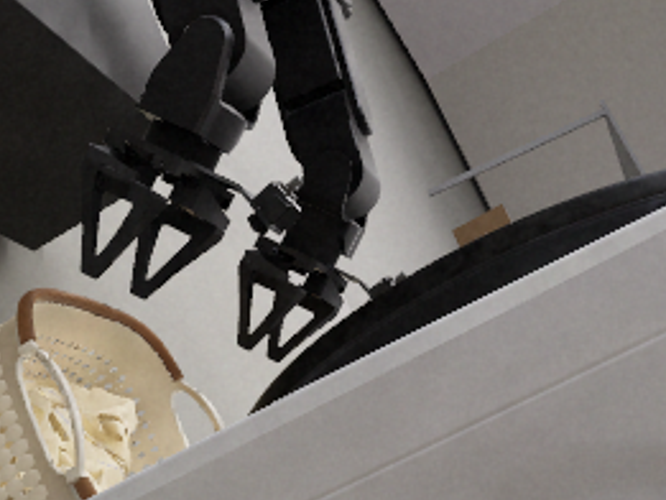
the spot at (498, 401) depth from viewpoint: 57.1 centimeters.
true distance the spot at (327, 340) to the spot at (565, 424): 18.2 centimeters.
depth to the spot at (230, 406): 174.2 centimeters.
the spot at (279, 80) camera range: 115.6 centimeters.
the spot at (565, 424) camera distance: 55.6 centimeters.
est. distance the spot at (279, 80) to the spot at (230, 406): 71.3 centimeters.
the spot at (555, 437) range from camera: 55.6 centimeters.
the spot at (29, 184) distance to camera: 113.4 centimeters.
